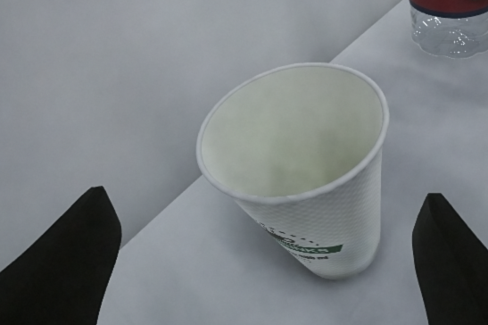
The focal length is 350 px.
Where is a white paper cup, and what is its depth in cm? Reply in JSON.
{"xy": [305, 123], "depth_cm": 20.3}
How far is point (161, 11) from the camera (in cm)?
24.8
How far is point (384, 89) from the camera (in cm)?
32.6
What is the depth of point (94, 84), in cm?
23.1
